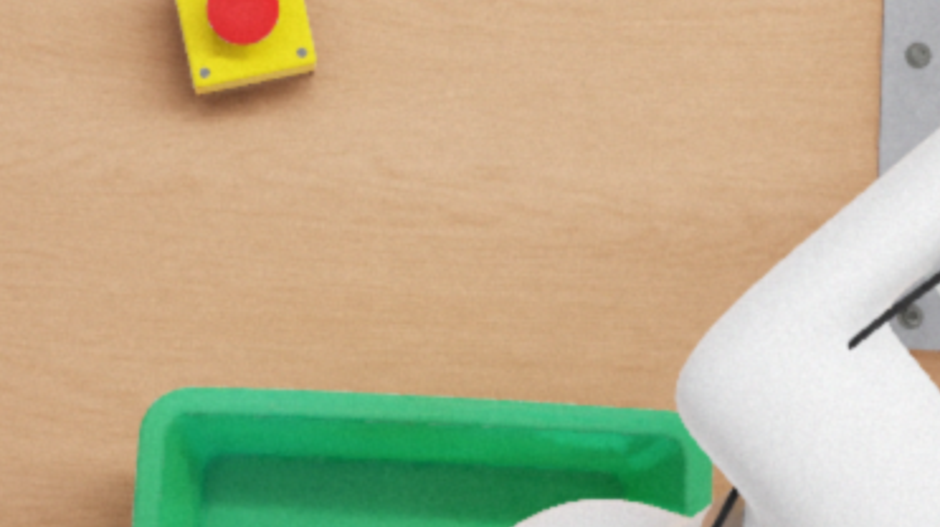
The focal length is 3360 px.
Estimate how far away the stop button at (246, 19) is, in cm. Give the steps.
Physical size: about 6.8 cm
Edge pixels: (182, 33), (306, 7)
Apparent size = sqrt((306 - 182)^2 + (33 - 7)^2) = 127 px
Distance from the camera = focal length * physical size / apparent size = 3360 * 6.8 / 127 = 179.9 cm
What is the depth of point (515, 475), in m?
1.857
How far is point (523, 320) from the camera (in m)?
1.874
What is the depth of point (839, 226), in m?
1.327
